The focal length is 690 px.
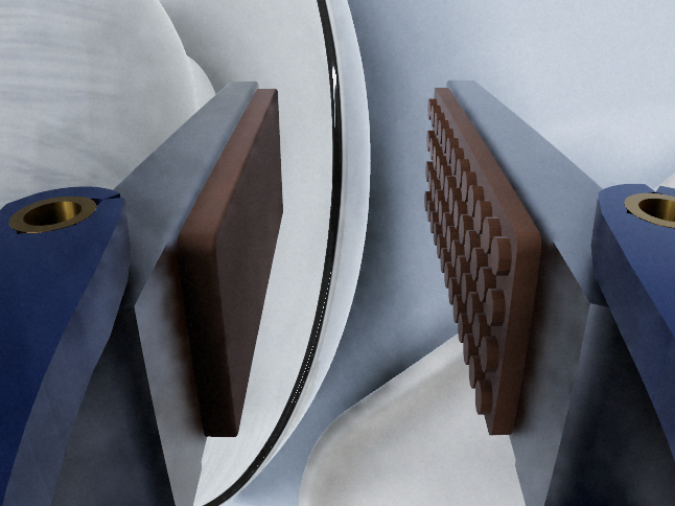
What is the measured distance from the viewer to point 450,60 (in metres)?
0.134

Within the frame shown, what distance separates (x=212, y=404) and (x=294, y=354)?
9.0 cm

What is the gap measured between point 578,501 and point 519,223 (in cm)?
2.2

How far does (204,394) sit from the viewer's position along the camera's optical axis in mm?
58

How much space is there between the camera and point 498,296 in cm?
5.5

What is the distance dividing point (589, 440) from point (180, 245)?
0.033m

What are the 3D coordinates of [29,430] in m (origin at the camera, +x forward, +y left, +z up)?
(0.024, 0.012, -0.007)

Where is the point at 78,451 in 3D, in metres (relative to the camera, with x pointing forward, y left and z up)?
(0.045, 0.018, -0.014)

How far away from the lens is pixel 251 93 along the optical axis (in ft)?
0.305

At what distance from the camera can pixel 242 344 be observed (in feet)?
0.212

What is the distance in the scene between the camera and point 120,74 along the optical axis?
108mm

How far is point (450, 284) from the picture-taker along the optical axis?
0.257 feet

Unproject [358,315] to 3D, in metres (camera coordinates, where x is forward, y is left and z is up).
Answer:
(0.156, -0.005, -0.014)

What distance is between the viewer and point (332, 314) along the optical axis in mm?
111

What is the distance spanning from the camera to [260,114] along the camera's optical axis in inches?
3.32
